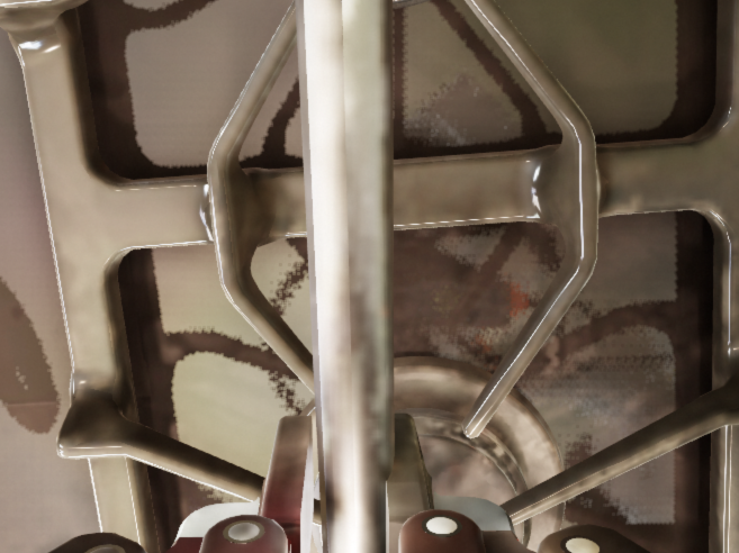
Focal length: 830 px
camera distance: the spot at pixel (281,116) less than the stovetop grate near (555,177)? No.
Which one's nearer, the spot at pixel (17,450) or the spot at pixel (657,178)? The spot at pixel (657,178).
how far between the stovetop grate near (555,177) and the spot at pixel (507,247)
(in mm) Roughly 49 mm.
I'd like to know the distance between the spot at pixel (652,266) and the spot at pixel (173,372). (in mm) Roughly 172 mm.
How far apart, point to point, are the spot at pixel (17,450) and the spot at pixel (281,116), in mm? Roughly 161 mm.
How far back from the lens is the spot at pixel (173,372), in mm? Roughly 299 mm.
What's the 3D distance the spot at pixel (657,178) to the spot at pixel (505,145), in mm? Roughly 51 mm.
